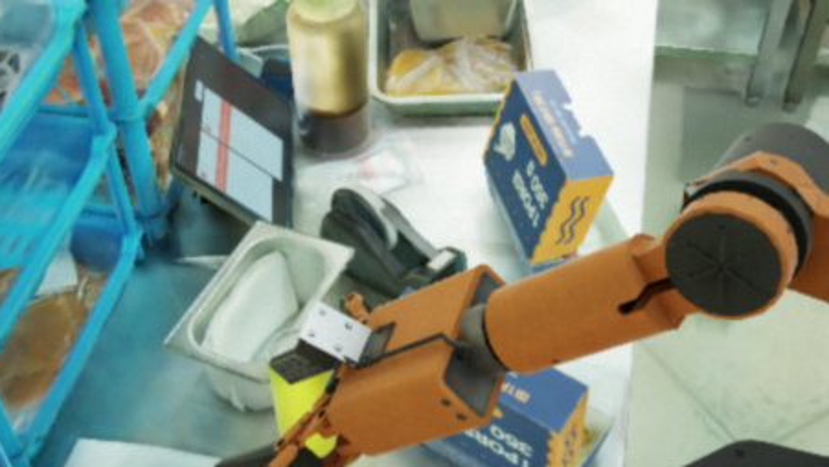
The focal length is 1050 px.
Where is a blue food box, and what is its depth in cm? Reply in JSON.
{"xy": [550, 190], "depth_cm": 100.1}
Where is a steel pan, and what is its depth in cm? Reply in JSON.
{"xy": [306, 258], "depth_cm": 103.1}
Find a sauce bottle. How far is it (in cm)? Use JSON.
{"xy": [340, 107], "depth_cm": 118.9}
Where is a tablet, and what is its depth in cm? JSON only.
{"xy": [241, 125], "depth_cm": 118.1}
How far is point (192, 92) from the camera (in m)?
1.143
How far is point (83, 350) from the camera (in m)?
1.004
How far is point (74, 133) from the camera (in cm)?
101.0
